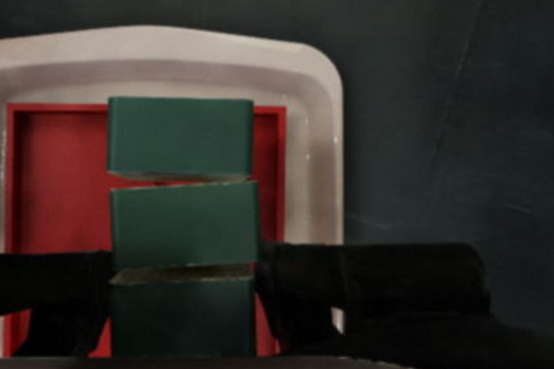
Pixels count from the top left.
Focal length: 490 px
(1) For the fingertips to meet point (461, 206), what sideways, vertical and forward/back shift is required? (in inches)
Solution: That's 4.2 in to the right, 0.0 in up and 2.0 in forward.
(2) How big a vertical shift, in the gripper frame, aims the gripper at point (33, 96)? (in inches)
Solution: It's 1.7 in up.
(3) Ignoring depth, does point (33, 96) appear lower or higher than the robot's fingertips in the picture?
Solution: Point (33, 96) is higher in the picture.
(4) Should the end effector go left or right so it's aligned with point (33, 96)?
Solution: Going by the photo, left.
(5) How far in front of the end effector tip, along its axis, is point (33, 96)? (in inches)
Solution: 2.5 in.
